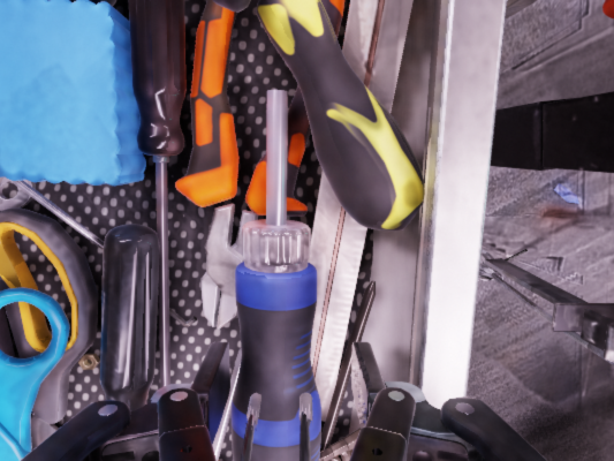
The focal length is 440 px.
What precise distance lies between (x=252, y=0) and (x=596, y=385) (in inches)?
48.60

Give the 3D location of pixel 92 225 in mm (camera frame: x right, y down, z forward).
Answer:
(-96, -2, 195)

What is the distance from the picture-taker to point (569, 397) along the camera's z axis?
3.506ft

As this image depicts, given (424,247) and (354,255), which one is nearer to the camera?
(424,247)

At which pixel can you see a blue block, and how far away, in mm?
(82, 99), 154 mm

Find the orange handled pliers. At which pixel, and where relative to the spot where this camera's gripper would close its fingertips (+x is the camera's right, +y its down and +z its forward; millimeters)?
[205,189], offset (-34, -69, -4)

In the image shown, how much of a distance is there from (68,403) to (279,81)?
0.182 m

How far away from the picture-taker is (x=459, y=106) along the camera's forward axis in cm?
13.4

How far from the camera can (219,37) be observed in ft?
0.556

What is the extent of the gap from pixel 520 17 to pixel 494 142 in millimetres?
475

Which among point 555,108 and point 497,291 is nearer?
point 555,108

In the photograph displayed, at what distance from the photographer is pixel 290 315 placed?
168 millimetres

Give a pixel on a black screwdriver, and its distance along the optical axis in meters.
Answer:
[151, 98], 0.167 meters

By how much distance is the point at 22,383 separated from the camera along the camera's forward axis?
189 millimetres

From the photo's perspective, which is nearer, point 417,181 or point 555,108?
point 417,181

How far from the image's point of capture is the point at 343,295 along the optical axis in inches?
7.76

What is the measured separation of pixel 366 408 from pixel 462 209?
7.0 centimetres

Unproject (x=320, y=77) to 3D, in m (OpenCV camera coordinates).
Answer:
(0.005, -0.052, 0.150)

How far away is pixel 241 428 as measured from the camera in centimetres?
17.8

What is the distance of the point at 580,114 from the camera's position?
1.378 feet
